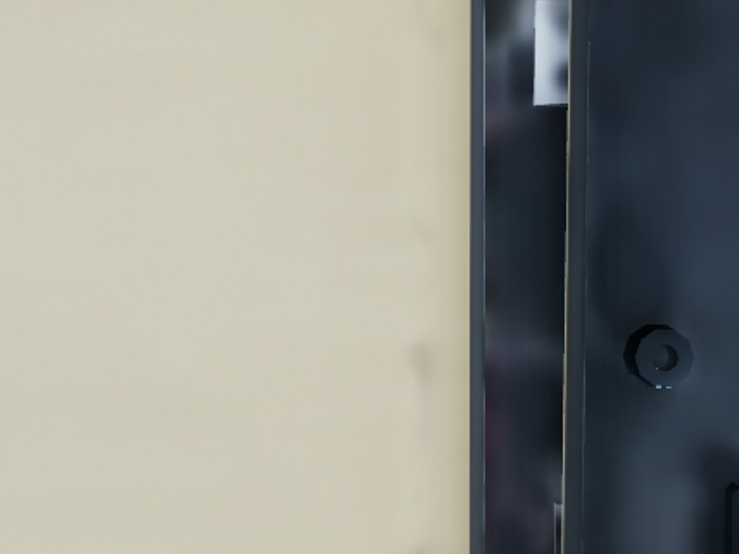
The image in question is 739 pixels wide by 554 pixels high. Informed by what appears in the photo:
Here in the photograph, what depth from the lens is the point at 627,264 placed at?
127mm

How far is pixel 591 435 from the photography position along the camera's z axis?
12.6cm

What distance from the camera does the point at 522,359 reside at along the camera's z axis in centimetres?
14.6

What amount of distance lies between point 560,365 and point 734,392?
2.4 centimetres

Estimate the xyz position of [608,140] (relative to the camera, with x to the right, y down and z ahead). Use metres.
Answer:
(0.022, -0.012, 0.127)

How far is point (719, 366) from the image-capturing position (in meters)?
0.126

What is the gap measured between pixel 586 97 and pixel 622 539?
0.040 metres

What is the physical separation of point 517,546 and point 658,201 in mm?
41

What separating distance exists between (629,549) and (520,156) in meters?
0.043

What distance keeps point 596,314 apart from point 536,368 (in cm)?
2.0

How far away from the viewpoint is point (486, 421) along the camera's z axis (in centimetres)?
14.6

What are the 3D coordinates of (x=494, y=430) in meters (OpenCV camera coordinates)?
(0.013, 0.016, 0.146)

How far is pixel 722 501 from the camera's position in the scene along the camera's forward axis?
0.126 metres

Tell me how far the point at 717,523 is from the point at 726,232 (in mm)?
26

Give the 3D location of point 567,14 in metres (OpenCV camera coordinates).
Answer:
(0.020, -0.027, 0.144)

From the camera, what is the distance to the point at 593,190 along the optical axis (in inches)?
4.99

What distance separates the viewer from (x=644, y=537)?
0.413ft

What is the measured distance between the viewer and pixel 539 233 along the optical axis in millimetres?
146
